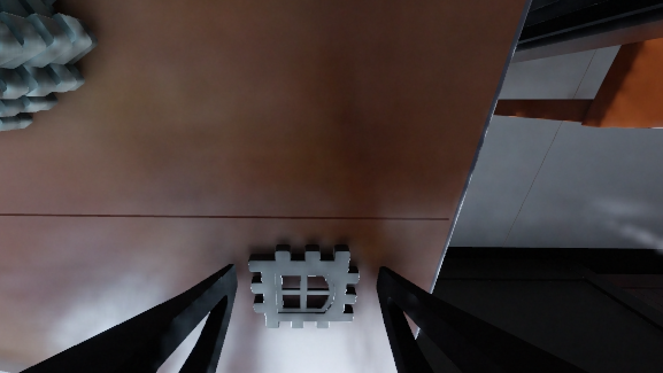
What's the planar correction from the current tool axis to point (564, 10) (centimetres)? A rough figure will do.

Go 31 cm to the right and 18 cm up.

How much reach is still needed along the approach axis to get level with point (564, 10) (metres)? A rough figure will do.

0.26 m or so.

